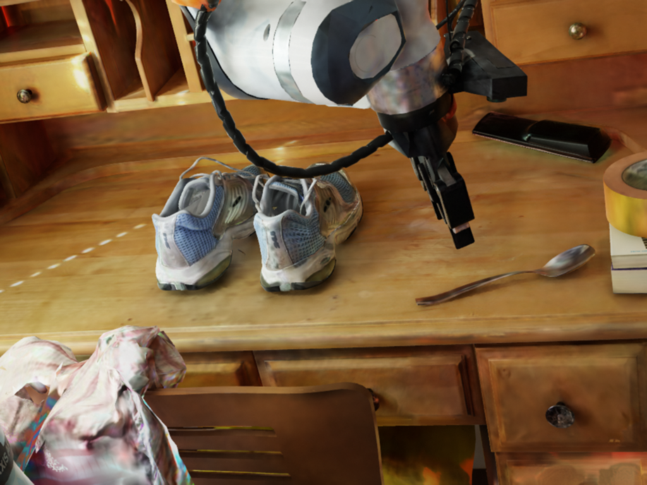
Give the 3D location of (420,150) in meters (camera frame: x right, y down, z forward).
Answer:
(0.095, -0.090, 1.007)

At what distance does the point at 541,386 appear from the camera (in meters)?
1.109

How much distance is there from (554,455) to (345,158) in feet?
1.446

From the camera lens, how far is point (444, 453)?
131.1cm

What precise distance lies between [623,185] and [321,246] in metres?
0.354

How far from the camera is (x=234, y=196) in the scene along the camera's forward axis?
1.316m

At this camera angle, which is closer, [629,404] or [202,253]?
[629,404]

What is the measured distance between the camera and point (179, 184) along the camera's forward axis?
1292mm

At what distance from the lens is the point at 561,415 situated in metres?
1.097

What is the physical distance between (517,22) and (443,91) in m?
0.338

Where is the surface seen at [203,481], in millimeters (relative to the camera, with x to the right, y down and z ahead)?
(-128, 256, 1100)

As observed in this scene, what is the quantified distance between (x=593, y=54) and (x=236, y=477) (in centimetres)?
66.7

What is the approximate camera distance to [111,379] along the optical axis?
3.265ft

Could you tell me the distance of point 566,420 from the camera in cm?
110.0

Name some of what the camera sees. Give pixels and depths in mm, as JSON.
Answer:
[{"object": "white book", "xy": [635, 247], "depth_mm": 1075}, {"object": "long black slab", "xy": [503, 124], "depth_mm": 1457}, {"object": "wooden drawer", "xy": [28, 99], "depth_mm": 1456}, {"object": "metal spoon", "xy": [577, 259], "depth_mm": 1147}]

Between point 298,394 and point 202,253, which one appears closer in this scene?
point 298,394

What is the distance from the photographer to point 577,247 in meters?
1.153

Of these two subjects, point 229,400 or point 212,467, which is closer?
point 229,400
